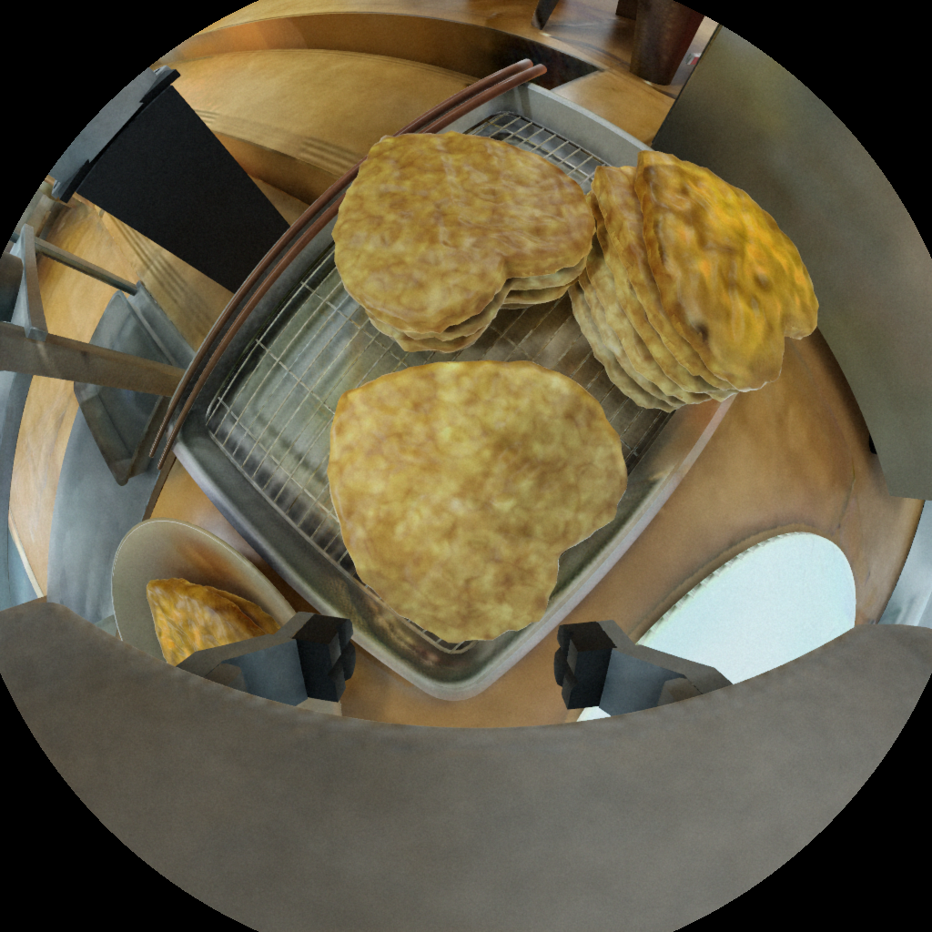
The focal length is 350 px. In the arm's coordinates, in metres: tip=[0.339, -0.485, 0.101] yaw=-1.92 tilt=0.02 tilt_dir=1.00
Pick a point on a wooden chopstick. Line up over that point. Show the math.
Wooden chopstick: at (238, 323)
Where the gripper would land: (461, 576)
Offset right in the picture ~ -0.143 m
Offset up in the picture ~ 0.131 m
Picture right, in the arm's axes = (cos(yaw), sin(yaw)) = (cos(-1.92), sin(-1.92)) = (-0.342, -0.940)
Picture up, in the arm's axes = (-sin(yaw), cos(yaw)) = (0.940, -0.342)
Move = offset right * picture right + offset up * picture up = -0.143 * (-0.342, -0.940) + 0.131 * (0.940, -0.342) = (0.172, 0.090) m
Target = tip + move = (0.339, -0.485) + (0.172, 0.090) = (0.511, -0.395) m
Length of the move = sqrt(0.172**2 + 0.090**2) = 0.194 m
Lined up to begin with (within 0.02 m)? 0.194 >= 0.02, so no
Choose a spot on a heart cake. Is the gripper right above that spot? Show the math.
Heart cake: at (720, 305)
Where the gripper would land: (461, 576)
Offset right in the picture ~ 0.106 m
Offset up in the picture ~ 0.116 m
Picture right, in the arm's axes = (cos(yaw), sin(yaw)) = (cos(-1.92), sin(-1.92)) = (-0.342, -0.940)
Picture up, in the arm's axes = (-sin(yaw), cos(yaw)) = (0.940, -0.342)
Move = offset right * picture right + offset up * picture up = 0.106 * (-0.342, -0.940) + 0.116 * (0.940, -0.342) = (0.073, -0.139) m
Target = tip + move = (0.339, -0.485) + (0.073, -0.139) = (0.412, -0.624) m
Length of the move = sqrt(0.073**2 + (-0.139)**2) = 0.157 m
Lined up (within 0.02 m)? 0.157 >= 0.02, so no
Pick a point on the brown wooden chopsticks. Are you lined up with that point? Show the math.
Brown wooden chopsticks: at (266, 265)
Where the gripper would land: (461, 576)
Offset right in the picture ~ -0.129 m
Offset up in the picture ~ 0.170 m
Picture right, in the arm's axes = (cos(yaw), sin(yaw)) = (cos(-1.92), sin(-1.92)) = (-0.342, -0.940)
Picture up, in the arm's axes = (-sin(yaw), cos(yaw)) = (0.940, -0.342)
Move = offset right * picture right + offset up * picture up = -0.129 * (-0.342, -0.940) + 0.170 * (0.940, -0.342) = (0.204, 0.063) m
Target = tip + move = (0.339, -0.485) + (0.204, 0.063) = (0.543, -0.422) m
Length of the move = sqrt(0.204**2 + 0.063**2) = 0.214 m
Lined up (within 0.02 m)? 0.214 >= 0.02, so no
